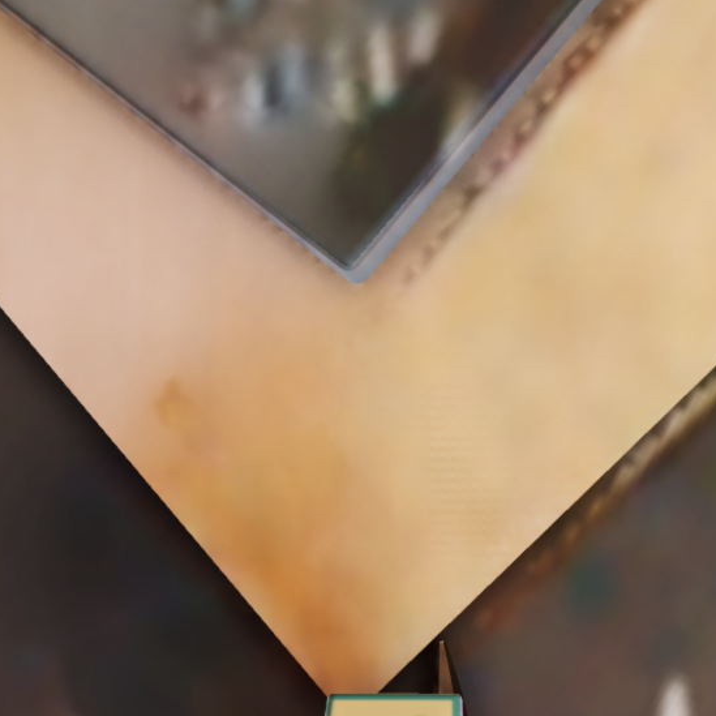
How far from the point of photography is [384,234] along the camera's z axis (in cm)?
26.8

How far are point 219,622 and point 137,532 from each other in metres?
0.028

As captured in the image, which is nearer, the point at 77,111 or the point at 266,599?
the point at 266,599

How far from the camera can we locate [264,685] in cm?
27.9

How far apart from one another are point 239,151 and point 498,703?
133 millimetres

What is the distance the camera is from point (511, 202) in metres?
0.282

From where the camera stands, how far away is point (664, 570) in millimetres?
271

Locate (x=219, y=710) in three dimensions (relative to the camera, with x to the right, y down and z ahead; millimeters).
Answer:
(-31, 80, 280)

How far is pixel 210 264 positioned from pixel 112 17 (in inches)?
2.20

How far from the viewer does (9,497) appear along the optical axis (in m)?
0.294

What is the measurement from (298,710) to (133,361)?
0.087 m

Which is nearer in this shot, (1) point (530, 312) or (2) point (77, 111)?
(1) point (530, 312)

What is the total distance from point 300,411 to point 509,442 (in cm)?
4.7

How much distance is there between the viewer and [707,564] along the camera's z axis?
10.64 inches

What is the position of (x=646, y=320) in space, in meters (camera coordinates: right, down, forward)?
(0.063, -0.008, 0.274)

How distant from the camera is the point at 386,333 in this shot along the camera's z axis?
0.281 metres

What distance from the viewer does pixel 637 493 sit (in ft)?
0.901

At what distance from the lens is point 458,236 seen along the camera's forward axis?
282mm

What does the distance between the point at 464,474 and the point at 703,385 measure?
0.187 feet

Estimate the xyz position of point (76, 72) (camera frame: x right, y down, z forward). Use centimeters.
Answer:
(-6.5, -6.5, 30.0)
